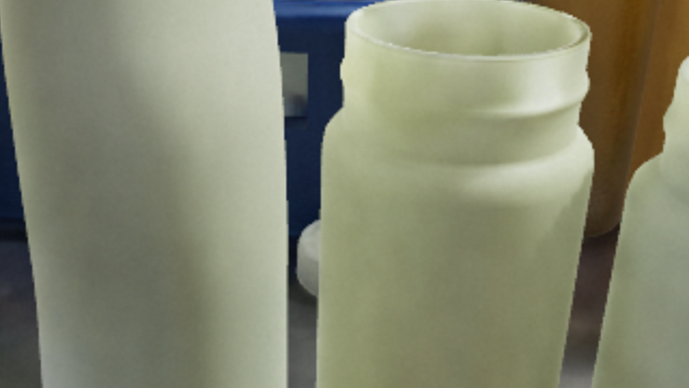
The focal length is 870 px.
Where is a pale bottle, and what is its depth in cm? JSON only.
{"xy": [494, 130], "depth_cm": 16.6}
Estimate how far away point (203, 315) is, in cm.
14.8
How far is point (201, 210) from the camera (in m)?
0.143
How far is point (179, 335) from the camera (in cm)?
14.9
